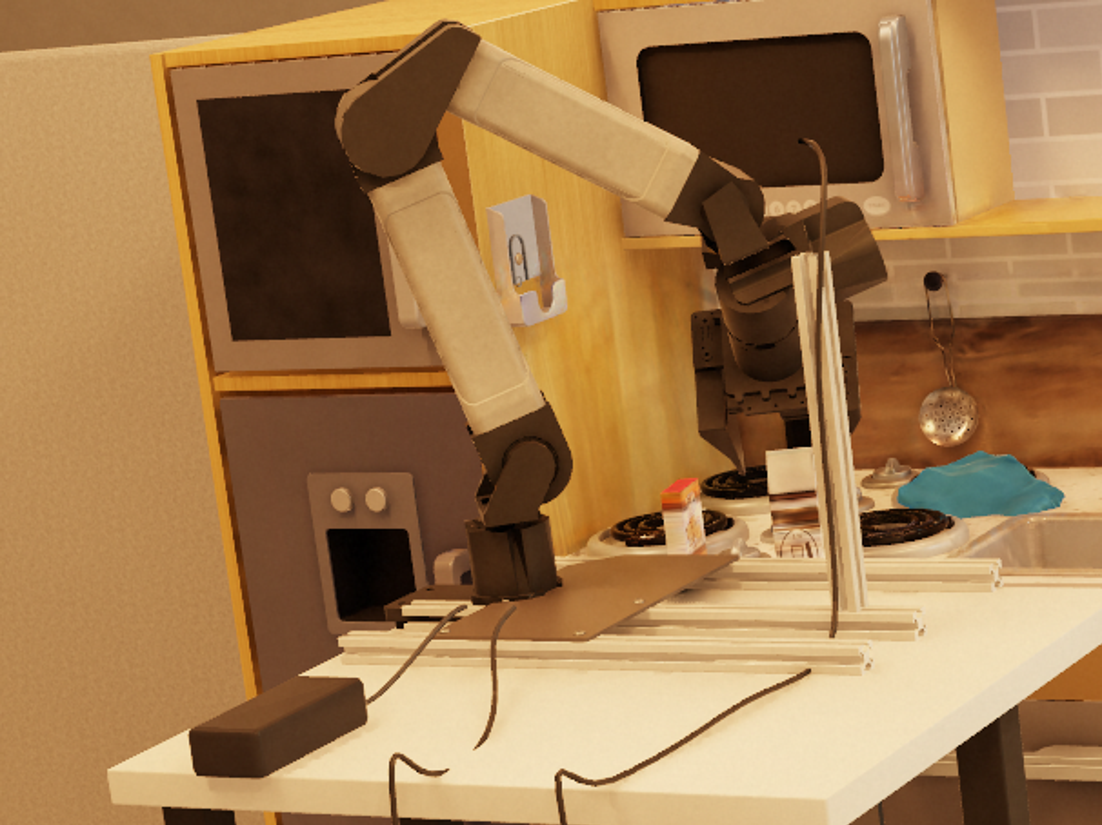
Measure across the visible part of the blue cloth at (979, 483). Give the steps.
Real size: about 12.1 cm
Edge pixels: (898, 489), (1043, 480)
Size in the image = sqrt((1043 - 898)^2 + (489 - 480)^2) = 145 px
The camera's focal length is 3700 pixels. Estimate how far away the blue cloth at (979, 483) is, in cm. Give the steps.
Distance from the camera = focal length * real size / size in the image = 3700 * 12.1 / 145 = 308.8 cm
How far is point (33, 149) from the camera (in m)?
3.760
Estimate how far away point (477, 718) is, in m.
2.478
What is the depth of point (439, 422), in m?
3.038
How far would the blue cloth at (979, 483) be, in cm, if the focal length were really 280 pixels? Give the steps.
Distance from the camera = focal length * real size / size in the image = 280 * 12.1 / 145 = 23.4 cm
